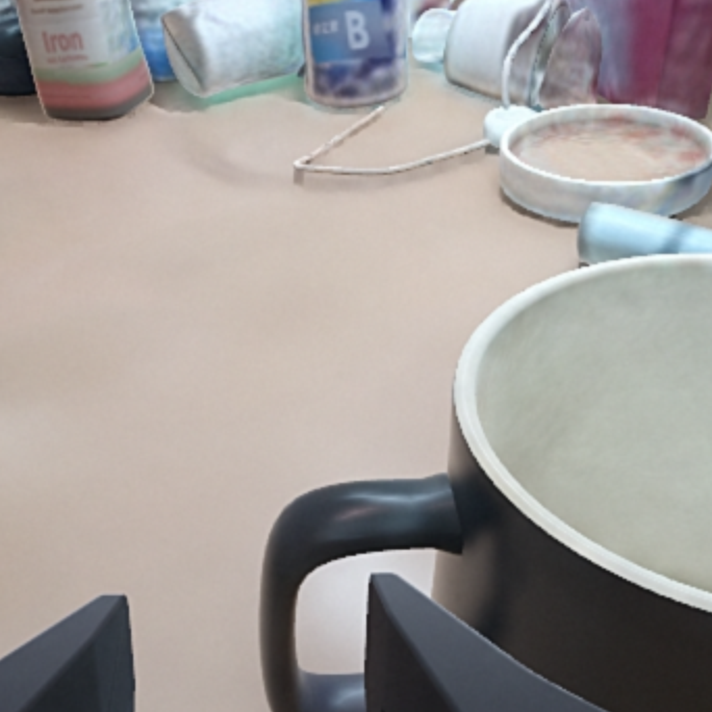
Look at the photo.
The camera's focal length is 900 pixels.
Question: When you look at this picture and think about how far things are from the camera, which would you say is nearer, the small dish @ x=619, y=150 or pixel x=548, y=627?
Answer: pixel x=548, y=627

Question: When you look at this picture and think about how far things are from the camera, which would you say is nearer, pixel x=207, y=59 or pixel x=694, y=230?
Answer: pixel x=694, y=230

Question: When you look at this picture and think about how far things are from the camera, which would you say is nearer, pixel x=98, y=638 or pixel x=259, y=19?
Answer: pixel x=98, y=638

